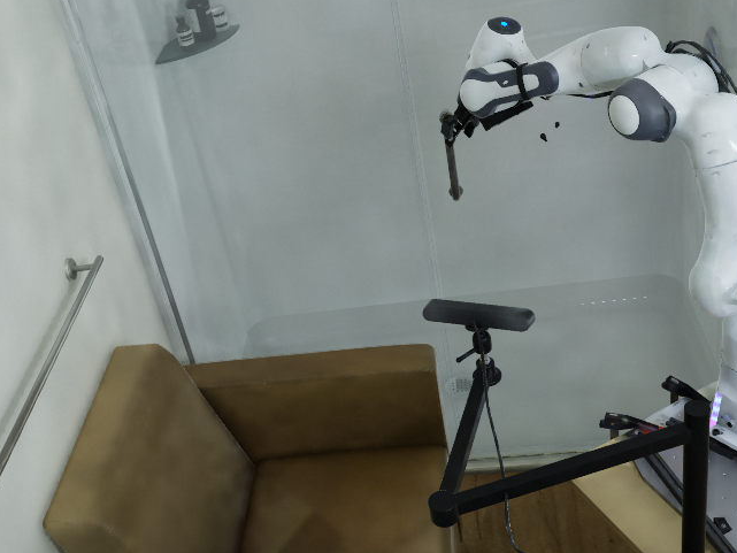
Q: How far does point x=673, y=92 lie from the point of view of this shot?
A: about 5.3 feet
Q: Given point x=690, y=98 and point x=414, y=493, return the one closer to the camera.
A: point x=690, y=98
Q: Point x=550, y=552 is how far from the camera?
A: about 8.7 feet
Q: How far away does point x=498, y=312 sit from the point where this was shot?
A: about 4.9 feet
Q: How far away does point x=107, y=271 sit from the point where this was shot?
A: about 7.5 feet
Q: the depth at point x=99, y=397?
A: about 6.9 feet
